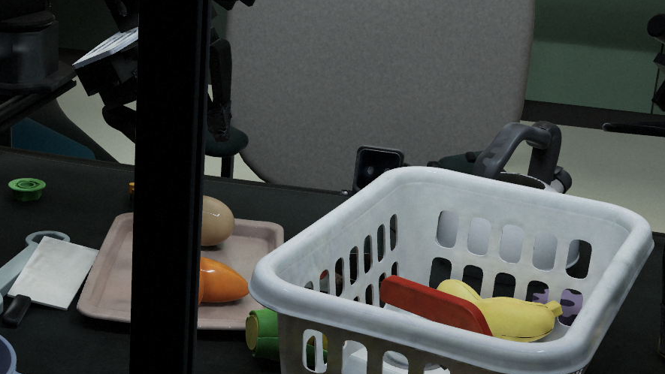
Prompt: Please report the distance between the lens and the point at (x=119, y=371).
Response: 0.818m

Prompt: Depth-wise, the white basket located at (x=536, y=366) or the point at (x=237, y=43): which comes first?
Response: The white basket located at (x=536, y=366)

Prompt: Estimate the distance between the camera and the white toy cleaver located at (x=43, y=287).
Response: 0.916m

Prompt: If I'm looking through this camera, how far away is the green toy nut located at (x=18, y=188)?
Response: 1.099m

